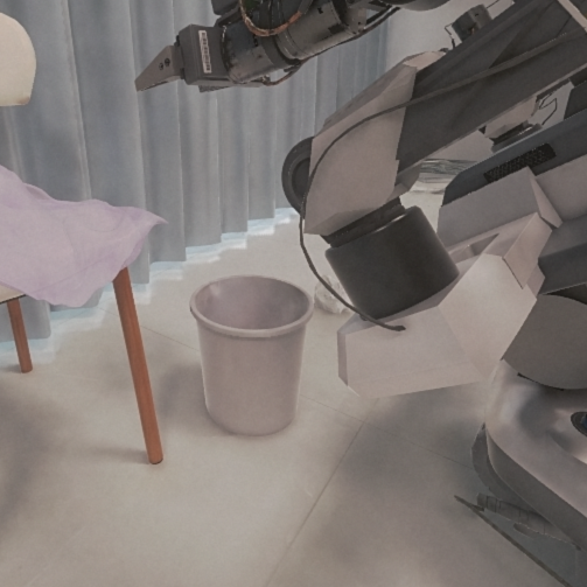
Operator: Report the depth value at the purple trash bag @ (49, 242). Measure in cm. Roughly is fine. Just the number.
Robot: 46
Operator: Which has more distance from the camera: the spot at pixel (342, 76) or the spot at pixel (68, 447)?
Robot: spot at pixel (342, 76)
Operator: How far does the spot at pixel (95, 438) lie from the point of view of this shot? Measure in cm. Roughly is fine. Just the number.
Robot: 81
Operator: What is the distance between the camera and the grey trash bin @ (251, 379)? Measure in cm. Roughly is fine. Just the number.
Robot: 80
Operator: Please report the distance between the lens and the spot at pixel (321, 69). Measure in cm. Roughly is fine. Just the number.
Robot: 217
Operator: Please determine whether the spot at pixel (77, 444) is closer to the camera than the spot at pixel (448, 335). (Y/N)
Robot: N
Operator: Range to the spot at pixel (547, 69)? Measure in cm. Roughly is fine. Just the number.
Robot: 28
